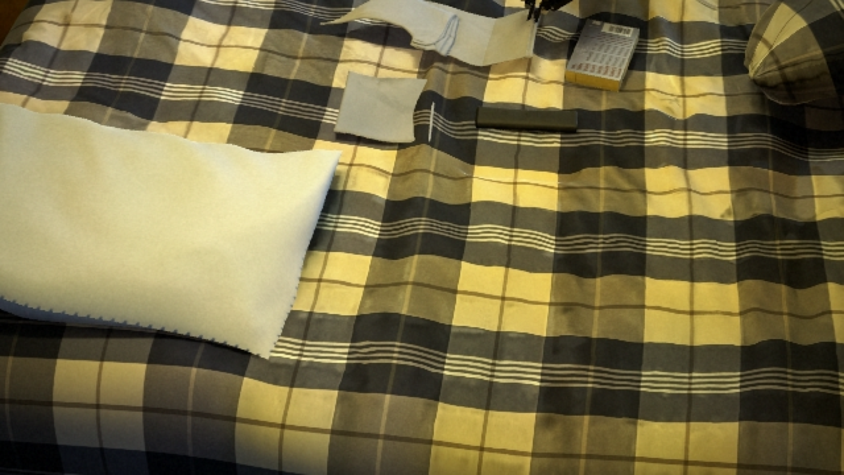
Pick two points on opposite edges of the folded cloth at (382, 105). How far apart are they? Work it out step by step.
Actual size ≈ 13.6 cm
Edges: (341, 97), (412, 112)
Apparent size = √((412 − 341)² + (112 − 97)²) = 73 px
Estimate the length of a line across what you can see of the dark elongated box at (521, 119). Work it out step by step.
Actual size ≈ 18.8 cm
Edges: (474, 117), (577, 122)
Apparent size = √((577 − 474)² + (122 − 117)²) = 103 px
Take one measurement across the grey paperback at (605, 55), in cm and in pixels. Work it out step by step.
Actual size ≈ 11.0 cm
Edges: (576, 44), (628, 64)
Apparent size = √((628 − 576)² + (64 − 44)²) = 56 px
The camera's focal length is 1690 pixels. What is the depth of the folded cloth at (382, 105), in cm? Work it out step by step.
Distance from the camera = focal length × actual size / apparent size = 1690 × 13.6 / 73 = 314.8 cm
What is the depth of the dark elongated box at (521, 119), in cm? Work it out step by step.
Distance from the camera = focal length × actual size / apparent size = 1690 × 18.8 / 103 = 308.5 cm
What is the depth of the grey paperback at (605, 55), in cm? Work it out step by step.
Distance from the camera = focal length × actual size / apparent size = 1690 × 11.0 / 56 = 332.0 cm
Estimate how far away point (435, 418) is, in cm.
256.8
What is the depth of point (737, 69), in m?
3.226
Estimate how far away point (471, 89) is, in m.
3.172
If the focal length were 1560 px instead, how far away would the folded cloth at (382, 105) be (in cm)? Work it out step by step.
Distance from the camera = focal length × actual size / apparent size = 1560 × 13.6 / 73 = 290.6 cm
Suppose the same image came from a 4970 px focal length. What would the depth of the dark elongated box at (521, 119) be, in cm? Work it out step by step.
Distance from the camera = focal length × actual size / apparent size = 4970 × 18.8 / 103 = 907.1 cm
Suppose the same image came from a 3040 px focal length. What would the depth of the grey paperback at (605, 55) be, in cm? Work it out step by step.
Distance from the camera = focal length × actual size / apparent size = 3040 × 11.0 / 56 = 597.1 cm
